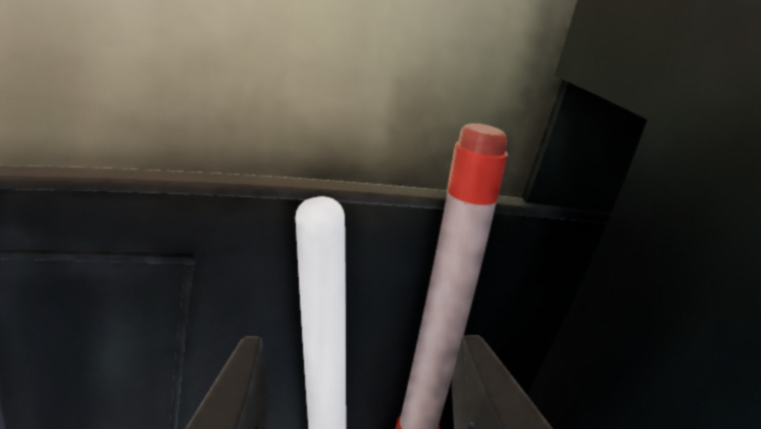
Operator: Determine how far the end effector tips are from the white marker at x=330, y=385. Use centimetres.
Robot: ~6.0 centimetres.
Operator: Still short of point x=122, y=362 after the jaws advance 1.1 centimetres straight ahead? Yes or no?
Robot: Yes.
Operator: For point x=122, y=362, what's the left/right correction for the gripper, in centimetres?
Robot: Left: 6.2 centimetres.
